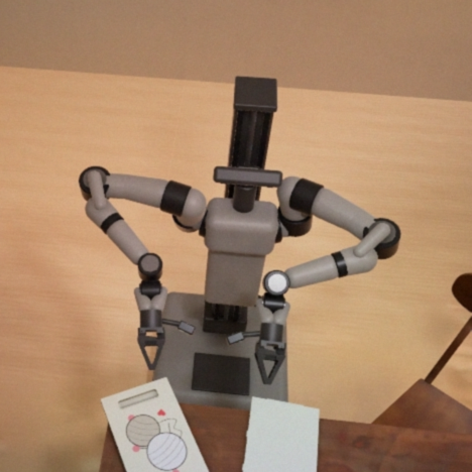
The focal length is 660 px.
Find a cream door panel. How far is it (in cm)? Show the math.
Location: (169, 440)
Endpoints: (119, 452), (188, 427)
Apparent size = √((188 − 119)² + (452 − 427)²) = 73 px
Real size ≈ 17.5 cm
Distance from the camera = focal length × real size / apparent size = 660 × 17.5 / 73 = 158.2 cm
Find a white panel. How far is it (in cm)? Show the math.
Location: (276, 453)
Endpoints: (247, 440), (317, 444)
Apparent size = √((317 − 247)² + (444 − 440)²) = 70 px
Real size ≈ 16.5 cm
Distance from the camera = focal length × real size / apparent size = 660 × 16.5 / 70 = 155.6 cm
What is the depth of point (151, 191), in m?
1.736
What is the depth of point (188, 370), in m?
2.313
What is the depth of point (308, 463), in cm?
151.6
